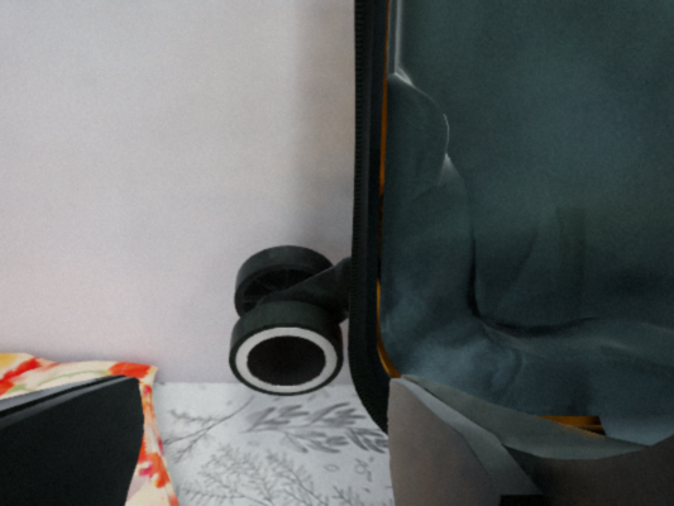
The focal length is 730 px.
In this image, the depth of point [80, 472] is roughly 0.092 meters.
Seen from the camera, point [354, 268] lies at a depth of 0.250 meters.
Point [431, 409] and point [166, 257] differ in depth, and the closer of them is point [431, 409].
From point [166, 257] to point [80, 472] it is 0.317 meters.
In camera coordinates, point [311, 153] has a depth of 0.374 meters.
